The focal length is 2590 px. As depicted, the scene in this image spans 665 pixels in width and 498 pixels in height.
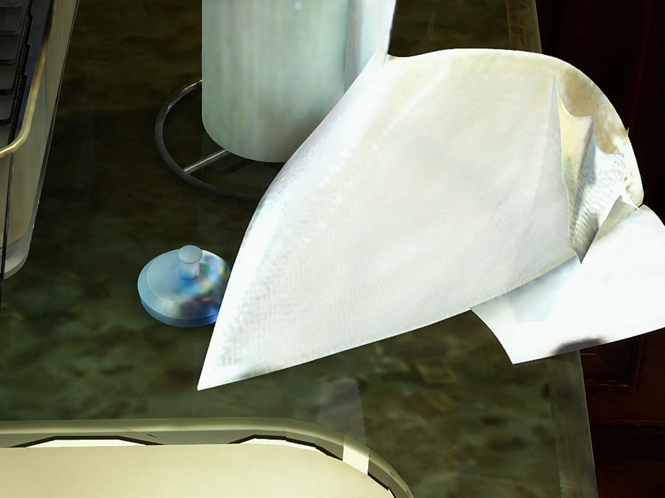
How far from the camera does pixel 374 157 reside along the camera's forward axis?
4.640 feet

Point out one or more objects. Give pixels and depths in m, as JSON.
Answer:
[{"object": "paper towel holder", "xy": [236, 196], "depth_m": 1.495}]

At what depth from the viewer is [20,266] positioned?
1394 millimetres

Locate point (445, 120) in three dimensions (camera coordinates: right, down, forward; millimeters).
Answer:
(62, -71, 1429)

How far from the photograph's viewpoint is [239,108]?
149.6cm

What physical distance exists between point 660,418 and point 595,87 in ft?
3.505

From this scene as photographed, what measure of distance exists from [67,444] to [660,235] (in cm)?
36.8

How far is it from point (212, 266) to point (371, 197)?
0.326 feet

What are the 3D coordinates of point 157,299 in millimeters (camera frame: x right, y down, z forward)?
(-96, 28, 1419)

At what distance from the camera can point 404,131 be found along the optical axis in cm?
142.1

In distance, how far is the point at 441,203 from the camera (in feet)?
4.681

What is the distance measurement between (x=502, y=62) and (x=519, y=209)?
0.083 m

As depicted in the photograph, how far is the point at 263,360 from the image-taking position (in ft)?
4.583

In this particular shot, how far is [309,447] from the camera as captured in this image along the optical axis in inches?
54.45

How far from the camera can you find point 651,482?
103.69 inches
